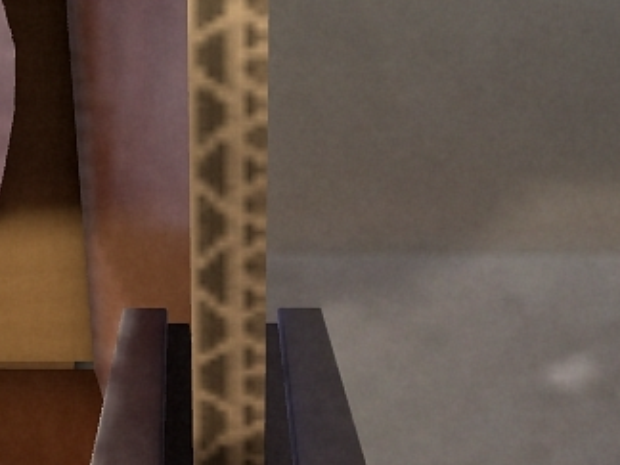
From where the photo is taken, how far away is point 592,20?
0.347 meters

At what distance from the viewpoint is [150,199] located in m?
0.249

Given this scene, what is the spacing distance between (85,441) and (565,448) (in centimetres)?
13.0

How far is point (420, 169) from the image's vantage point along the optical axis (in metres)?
0.355

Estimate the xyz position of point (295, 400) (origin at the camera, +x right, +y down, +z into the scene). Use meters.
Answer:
(-0.001, 0.014, 0.127)

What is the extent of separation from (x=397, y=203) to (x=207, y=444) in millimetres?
251

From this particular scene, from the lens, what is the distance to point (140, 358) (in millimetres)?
132

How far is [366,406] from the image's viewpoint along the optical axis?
0.379 meters

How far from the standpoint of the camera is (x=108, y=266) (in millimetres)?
307

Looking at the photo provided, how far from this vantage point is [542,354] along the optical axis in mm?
382

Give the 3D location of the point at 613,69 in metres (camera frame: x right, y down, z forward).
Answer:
(0.067, -0.036, 0.353)

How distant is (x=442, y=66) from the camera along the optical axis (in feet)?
1.132

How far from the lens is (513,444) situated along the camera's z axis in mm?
392

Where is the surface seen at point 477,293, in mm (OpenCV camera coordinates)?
(39, 14, 371)
